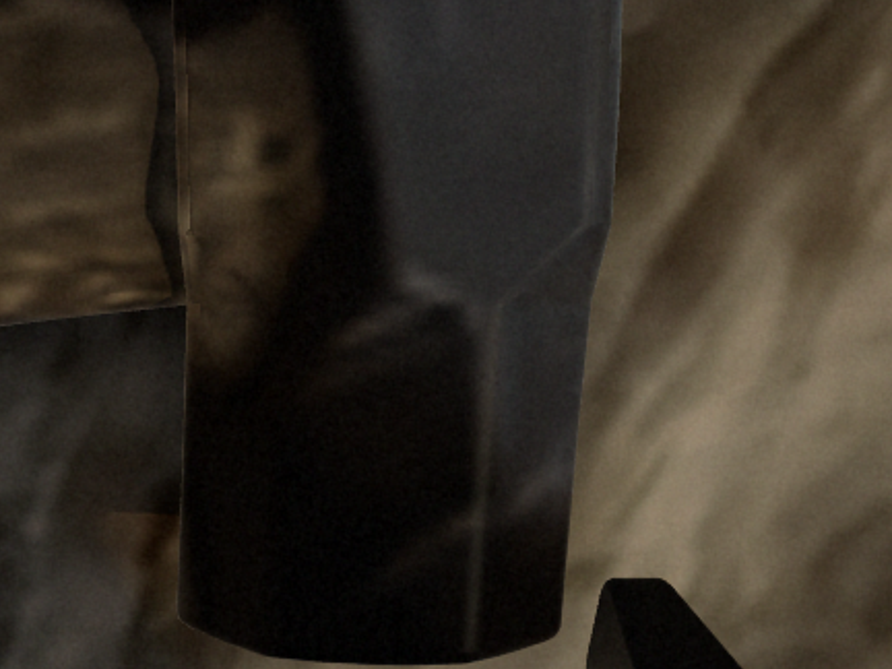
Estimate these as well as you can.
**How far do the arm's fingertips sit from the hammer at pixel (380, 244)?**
Estimated at 4.2 centimeters.

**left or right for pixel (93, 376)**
For pixel (93, 376), it's left.

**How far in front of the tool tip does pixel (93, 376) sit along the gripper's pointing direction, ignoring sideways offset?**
6.8 centimeters in the pointing direction.

